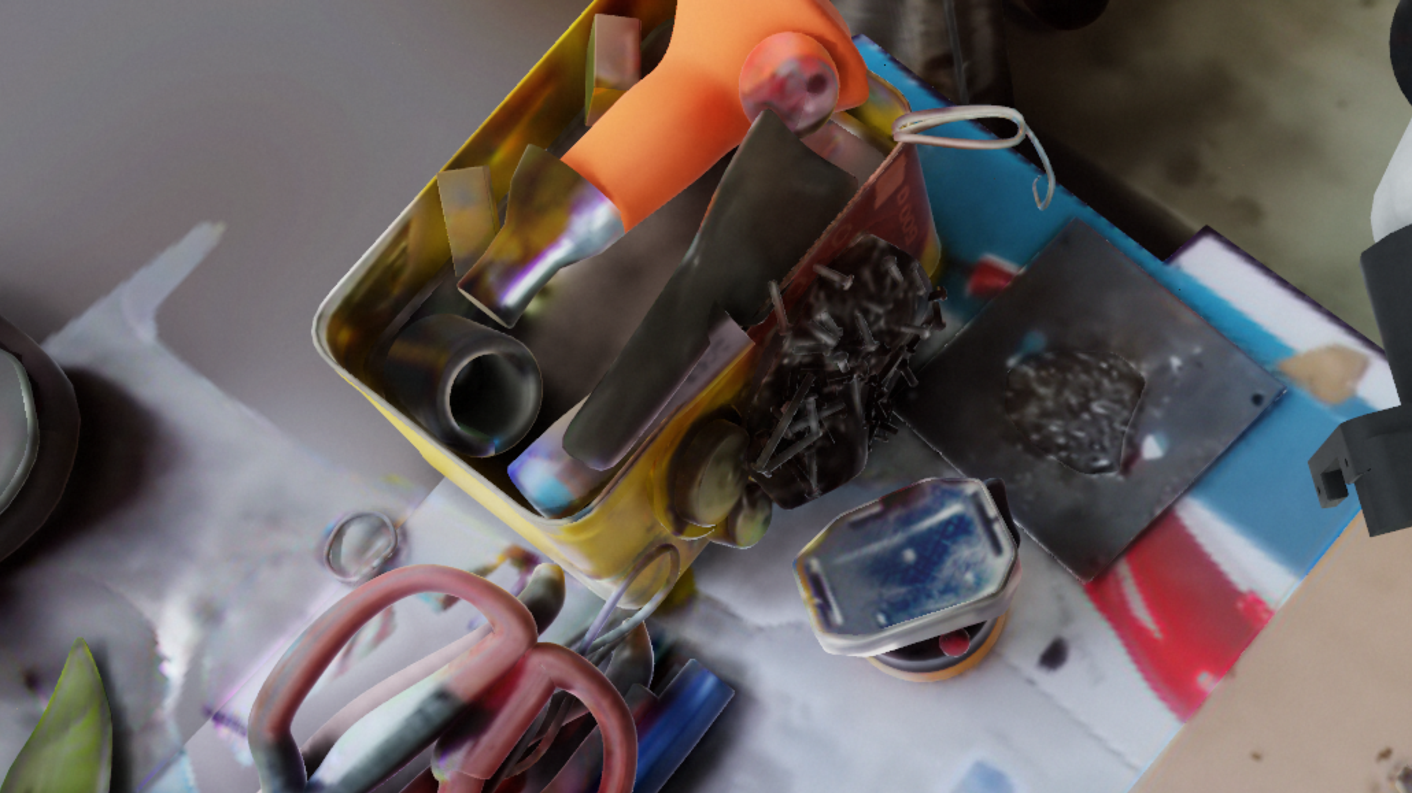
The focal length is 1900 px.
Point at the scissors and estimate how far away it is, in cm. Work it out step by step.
Pixel: (473, 712)
Edge pixels: (262, 687), (634, 722)
Span in the image = √((634 − 262)² + (722 − 687)²) = 374 px
True span ≈ 12.8 cm
Depth = focal length × true span / span in the image = 1900 × 12.8 / 374 = 65.0 cm
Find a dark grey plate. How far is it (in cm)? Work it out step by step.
Pixel: (1091, 421)
Edge pixels: (991, 300), (1182, 491)
Span in the image = √((1182 − 991)² + (491 − 300)²) = 270 px
True span ≈ 10.4 cm
Depth = focal length × true span / span in the image = 1900 × 10.4 / 270 = 73.2 cm
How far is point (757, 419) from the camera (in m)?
0.653
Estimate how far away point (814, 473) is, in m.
0.661
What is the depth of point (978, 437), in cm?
70.4
